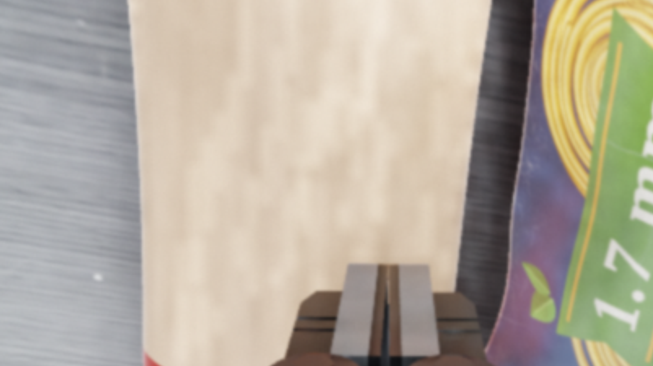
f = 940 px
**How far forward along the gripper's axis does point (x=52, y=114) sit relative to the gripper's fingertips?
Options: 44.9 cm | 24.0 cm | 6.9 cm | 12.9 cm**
6.9 cm

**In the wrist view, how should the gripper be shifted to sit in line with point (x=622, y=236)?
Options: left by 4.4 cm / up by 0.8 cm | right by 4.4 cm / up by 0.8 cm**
right by 4.4 cm / up by 0.8 cm

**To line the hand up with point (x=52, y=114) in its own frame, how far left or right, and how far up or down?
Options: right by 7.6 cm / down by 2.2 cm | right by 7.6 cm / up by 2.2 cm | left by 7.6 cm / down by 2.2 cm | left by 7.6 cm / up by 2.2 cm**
left by 7.6 cm / up by 2.2 cm

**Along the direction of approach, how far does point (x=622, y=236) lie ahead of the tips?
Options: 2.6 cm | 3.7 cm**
2.6 cm

